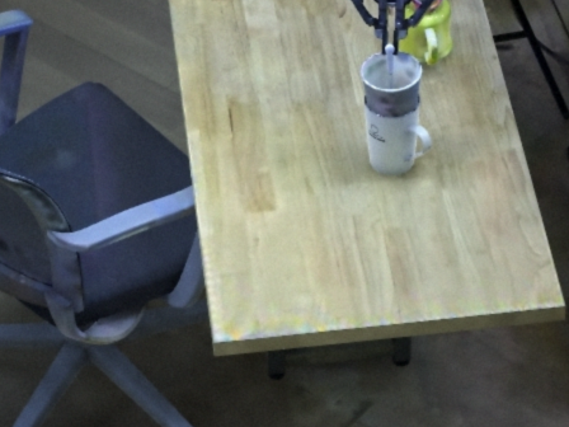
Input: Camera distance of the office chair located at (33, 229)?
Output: 3.76 meters
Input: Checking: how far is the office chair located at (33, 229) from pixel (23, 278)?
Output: 0.11 meters
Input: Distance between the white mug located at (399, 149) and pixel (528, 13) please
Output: 1.43 meters
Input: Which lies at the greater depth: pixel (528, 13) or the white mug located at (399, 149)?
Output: pixel (528, 13)
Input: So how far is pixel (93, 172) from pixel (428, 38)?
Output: 0.63 meters
